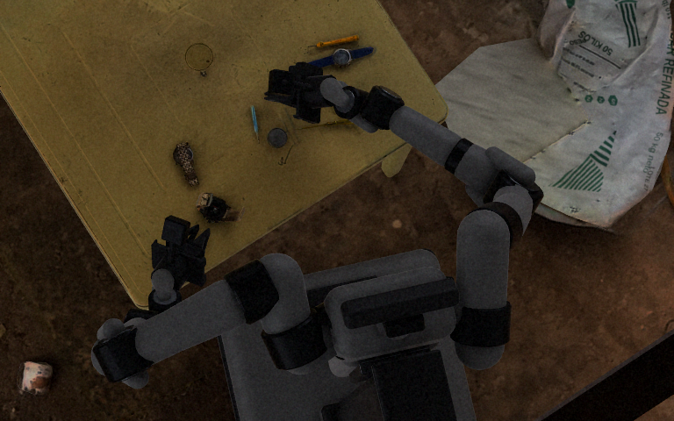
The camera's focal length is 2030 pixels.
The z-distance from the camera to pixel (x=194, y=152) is three hundred sixty-nine centimetres.
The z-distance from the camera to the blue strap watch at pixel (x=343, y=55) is three hundred seventy-three centimetres.
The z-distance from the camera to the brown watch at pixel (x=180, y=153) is three hundred sixty-eight centimetres.
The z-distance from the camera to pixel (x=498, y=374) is four hundred thirty-six centimetres.
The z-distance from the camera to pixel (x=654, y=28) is four hundred forty-five centimetres.
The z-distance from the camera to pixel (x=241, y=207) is three hundred sixty-eight centimetres.
